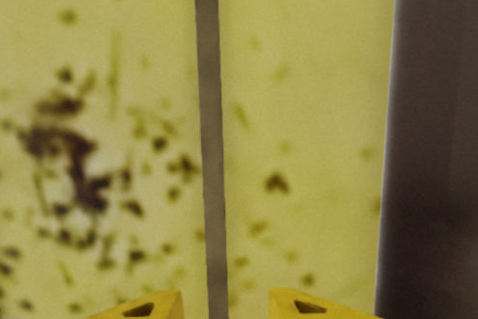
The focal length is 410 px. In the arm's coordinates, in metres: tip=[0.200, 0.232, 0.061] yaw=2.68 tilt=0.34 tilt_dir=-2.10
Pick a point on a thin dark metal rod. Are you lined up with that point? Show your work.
Thin dark metal rod: pixel (212, 61)
Going straight down, the gripper lands at: (224, 263)
Offset right in the image: about -0.002 m
Offset up in the image: about 0.057 m
Image right, in the arm's axes = (cos(yaw), sin(yaw)) = (cos(2.68), sin(2.68)) = (-0.895, 0.445)
Image up, in the arm's axes = (-sin(yaw), cos(yaw)) = (-0.445, -0.895)
Move = offset right * image right + offset up * image up = -0.002 * (-0.895, 0.445) + 0.057 * (-0.445, -0.895) = (-0.024, -0.052) m
New position = tip + move = (0.200, 0.232) + (-0.024, -0.052) = (0.176, 0.180) m
Distance to move = sqrt((-0.024)^2 + (-0.052)^2) = 0.057 m
Lined up (within 0.02 m)? 0.057 >= 0.02, so no
